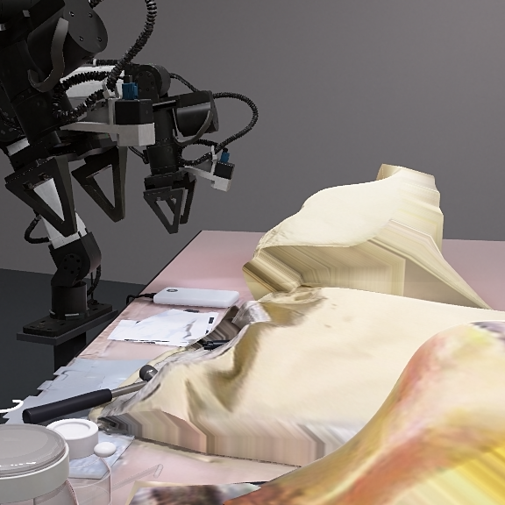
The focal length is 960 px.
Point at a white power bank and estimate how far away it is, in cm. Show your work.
Pixel: (184, 294)
Opposite edges: (128, 295), (238, 298)
Size in pixels = sqrt((238 - 128)**2 + (298 - 295)**2) = 110 px
Physical size ~ 21.9 cm
Depth = focal length * physical size / size in pixels = 960 * 21.9 / 110 = 191.1 cm
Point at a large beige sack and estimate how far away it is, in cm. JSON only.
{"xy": [408, 218], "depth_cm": 148.2}
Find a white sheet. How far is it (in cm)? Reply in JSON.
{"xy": [191, 327], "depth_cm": 166.8}
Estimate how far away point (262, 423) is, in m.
1.124
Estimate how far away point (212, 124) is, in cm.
158.9
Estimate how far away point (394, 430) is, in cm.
59.8
